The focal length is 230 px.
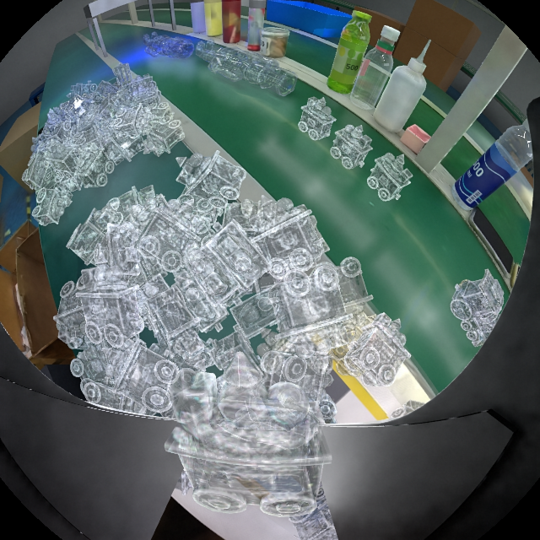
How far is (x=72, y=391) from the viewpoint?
0.226 metres

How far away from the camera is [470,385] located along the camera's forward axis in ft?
0.057

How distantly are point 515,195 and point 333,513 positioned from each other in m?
0.895

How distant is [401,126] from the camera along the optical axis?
0.369m

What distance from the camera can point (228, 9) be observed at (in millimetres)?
382

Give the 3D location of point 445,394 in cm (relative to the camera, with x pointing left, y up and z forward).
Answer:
(-2.2, -1.6, 2.1)

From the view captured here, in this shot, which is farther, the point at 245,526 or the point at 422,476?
the point at 245,526

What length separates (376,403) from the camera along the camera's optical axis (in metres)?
0.229

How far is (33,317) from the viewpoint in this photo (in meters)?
0.433

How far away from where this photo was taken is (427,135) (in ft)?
1.163

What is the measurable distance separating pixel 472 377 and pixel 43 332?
0.848 meters

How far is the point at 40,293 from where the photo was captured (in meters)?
0.515

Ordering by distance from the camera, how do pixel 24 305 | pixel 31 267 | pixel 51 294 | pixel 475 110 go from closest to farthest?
1. pixel 475 110
2. pixel 24 305
3. pixel 31 267
4. pixel 51 294

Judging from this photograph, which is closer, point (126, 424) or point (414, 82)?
point (126, 424)

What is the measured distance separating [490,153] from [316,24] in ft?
3.017

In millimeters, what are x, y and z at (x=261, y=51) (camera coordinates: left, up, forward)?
(23, 617, 461)

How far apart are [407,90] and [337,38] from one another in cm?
79.0
